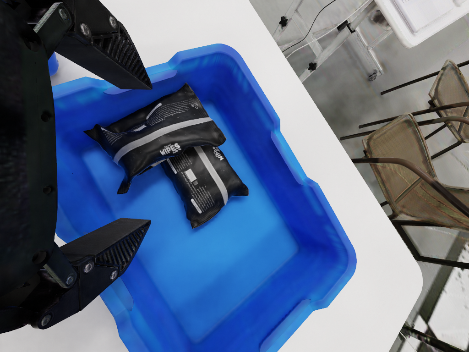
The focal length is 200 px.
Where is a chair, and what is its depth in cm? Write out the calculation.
Location: (395, 153)
Edges: (404, 113), (404, 218)
Size in pixels = 218 - 113 = 105 px
Physical size ~ 52.4 cm
Distance = focal length * physical size / size in pixels = 200 * 52.4 / 105 = 99.8 cm
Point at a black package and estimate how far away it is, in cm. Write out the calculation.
Location: (207, 190)
Edges: (178, 195), (230, 165)
Size in pixels = sqrt((230 - 178)**2 + (195 - 165)**2) = 60 px
Physical size ~ 7.4 cm
Distance = focal length * physical size / size in pixels = 200 * 7.4 / 60 = 24.7 cm
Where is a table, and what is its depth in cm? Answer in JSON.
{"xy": [393, 21], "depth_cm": 63.9}
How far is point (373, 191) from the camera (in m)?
1.46
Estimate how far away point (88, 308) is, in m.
0.21
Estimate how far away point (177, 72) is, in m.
0.22
